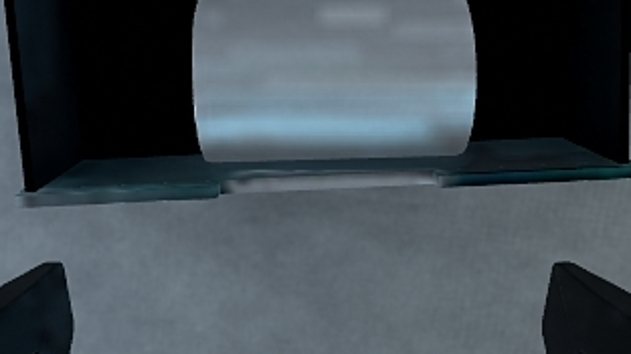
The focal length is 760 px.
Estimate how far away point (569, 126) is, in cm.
19.1
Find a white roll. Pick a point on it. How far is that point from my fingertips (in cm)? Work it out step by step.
Where the fingertips would meet: at (308, 293), depth ~ 12.3 cm
White roll: at (334, 83), depth ~ 15.9 cm
Ahead = object depth - fingertip depth = 15.9 - 12.3 = 3.6 cm
Right of the fingertips ~ 0.6 cm
Down from the fingertips ~ -3.7 cm
Straight-line distance = sqrt(ahead**2 + right**2 + down**2) = sqrt(3.6**2 + 0.6**2 + (-3.7)**2) = 5.2 cm
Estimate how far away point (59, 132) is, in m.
0.181
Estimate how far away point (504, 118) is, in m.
0.197
